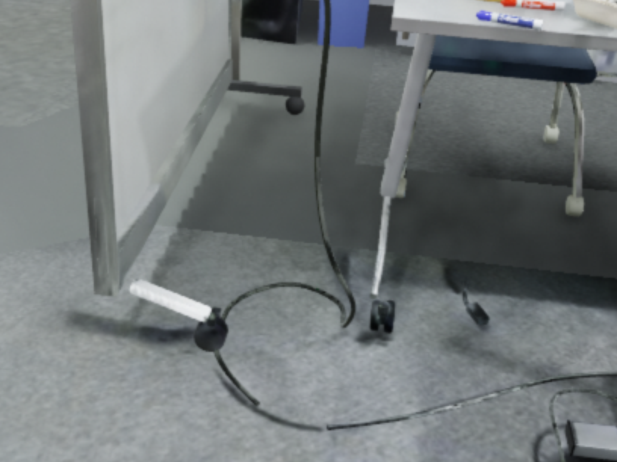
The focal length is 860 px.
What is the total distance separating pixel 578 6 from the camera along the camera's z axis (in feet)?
5.27

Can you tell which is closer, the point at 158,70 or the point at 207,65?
the point at 158,70

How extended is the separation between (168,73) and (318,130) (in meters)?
0.74

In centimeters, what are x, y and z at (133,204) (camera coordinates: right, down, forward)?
(-40.9, -6.2, 200.6)

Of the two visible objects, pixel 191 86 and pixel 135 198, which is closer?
pixel 135 198

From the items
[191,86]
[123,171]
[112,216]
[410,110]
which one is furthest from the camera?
[191,86]

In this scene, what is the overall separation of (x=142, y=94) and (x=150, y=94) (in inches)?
2.48

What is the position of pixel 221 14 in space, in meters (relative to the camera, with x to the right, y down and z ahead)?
(-0.279, -0.697, 2.730)

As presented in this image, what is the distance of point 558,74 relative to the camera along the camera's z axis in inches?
88.87

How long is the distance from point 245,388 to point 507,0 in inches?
36.51

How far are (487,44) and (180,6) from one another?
2.766 ft

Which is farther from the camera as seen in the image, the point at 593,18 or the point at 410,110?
the point at 410,110

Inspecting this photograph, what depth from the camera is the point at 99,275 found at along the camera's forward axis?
180.5cm

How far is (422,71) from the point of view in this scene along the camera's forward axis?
197.2cm

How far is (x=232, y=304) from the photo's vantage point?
78.68 inches

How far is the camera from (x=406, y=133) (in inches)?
80.90

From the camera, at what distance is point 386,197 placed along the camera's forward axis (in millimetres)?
2147

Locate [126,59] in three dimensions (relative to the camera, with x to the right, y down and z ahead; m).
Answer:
(-0.389, -0.367, 1.817)

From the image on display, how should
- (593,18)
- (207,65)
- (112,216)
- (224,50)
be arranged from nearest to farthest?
(593,18) < (112,216) < (207,65) < (224,50)

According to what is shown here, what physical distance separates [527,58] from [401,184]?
49.5 centimetres

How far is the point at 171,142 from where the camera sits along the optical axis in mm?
2289

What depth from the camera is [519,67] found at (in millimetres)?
2262

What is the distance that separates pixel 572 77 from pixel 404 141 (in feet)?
1.76
